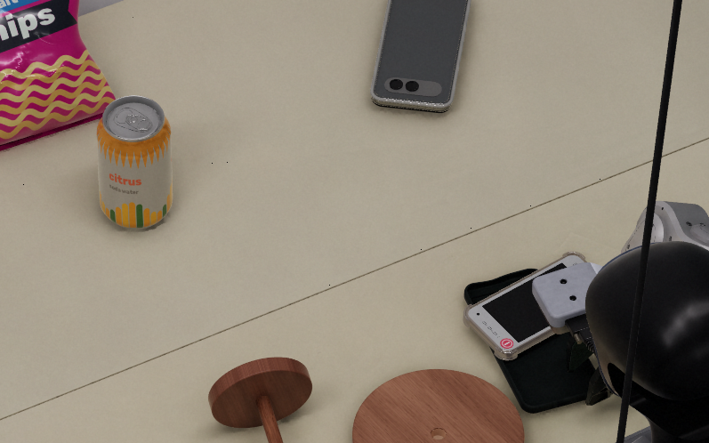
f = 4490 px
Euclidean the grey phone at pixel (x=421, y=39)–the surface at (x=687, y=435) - 0.86 meters
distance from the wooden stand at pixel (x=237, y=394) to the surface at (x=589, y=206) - 0.42 meters
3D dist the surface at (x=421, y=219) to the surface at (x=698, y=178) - 0.25 meters
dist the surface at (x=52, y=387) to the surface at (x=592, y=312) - 0.70 meters
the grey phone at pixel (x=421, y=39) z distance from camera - 4.10 meters
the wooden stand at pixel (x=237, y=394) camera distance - 3.76 meters
